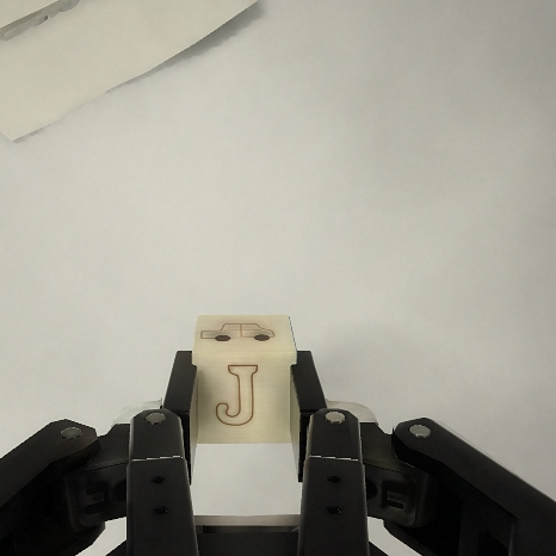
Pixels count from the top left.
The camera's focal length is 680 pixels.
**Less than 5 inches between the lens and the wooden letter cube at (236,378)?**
no

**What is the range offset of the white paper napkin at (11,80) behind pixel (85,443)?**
approximately 4.7 inches

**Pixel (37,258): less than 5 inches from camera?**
no

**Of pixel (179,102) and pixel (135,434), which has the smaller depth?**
pixel (135,434)

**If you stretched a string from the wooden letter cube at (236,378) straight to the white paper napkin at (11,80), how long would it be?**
approximately 6.4 inches

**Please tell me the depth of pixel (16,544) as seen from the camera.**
approximately 5.2 inches

